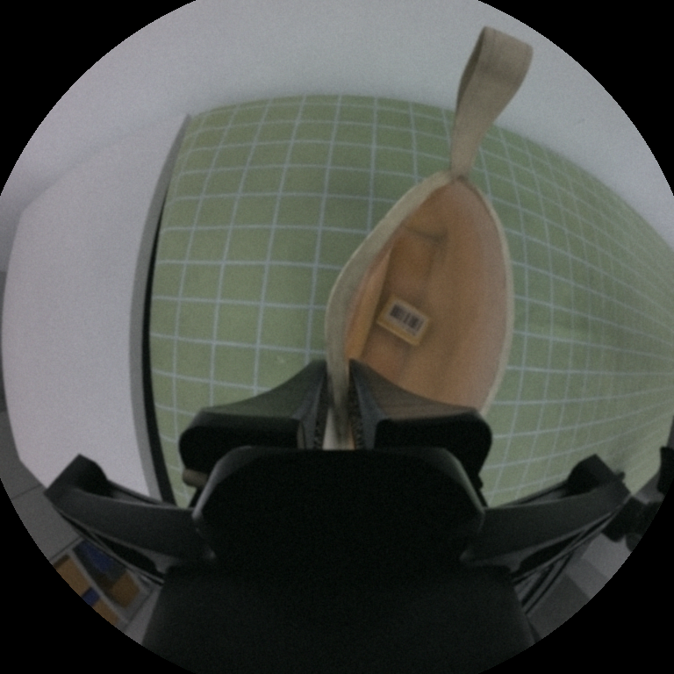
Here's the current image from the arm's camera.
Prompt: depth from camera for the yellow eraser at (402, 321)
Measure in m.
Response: 0.166

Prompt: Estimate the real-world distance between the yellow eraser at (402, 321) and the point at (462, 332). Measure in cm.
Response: 4.2

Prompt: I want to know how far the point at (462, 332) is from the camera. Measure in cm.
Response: 14.9

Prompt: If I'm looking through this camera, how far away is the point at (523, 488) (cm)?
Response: 23.0

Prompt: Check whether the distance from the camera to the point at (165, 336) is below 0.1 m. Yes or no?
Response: no

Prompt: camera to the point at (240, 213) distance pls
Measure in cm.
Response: 23.0

